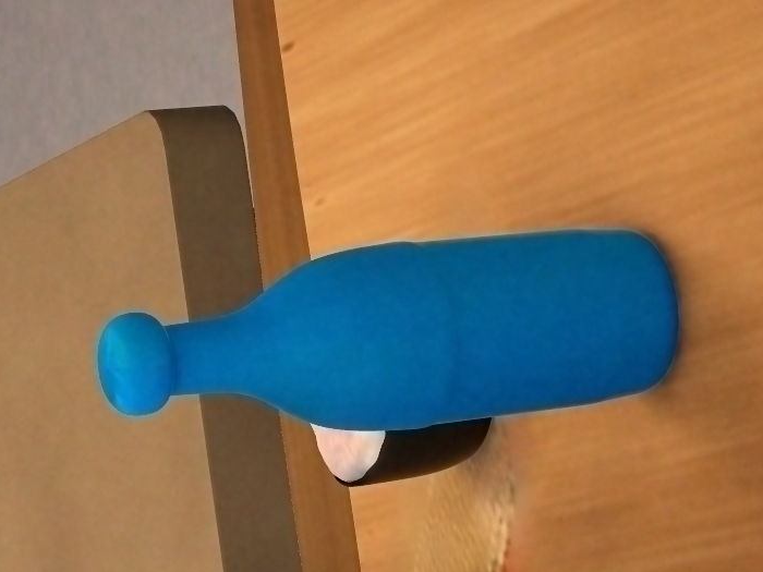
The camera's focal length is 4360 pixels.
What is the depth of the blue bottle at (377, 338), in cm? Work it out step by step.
Real size ≈ 10.8 cm
Edges: (98, 369), (677, 305)
Size in the image = sqrt((677 - 98)^2 + (369 - 305)^2) = 583 px
Distance from the camera = focal length * real size / size in the image = 4360 * 10.8 / 583 = 80.8 cm
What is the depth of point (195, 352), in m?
0.75
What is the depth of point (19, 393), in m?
1.16
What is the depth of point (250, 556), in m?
1.05
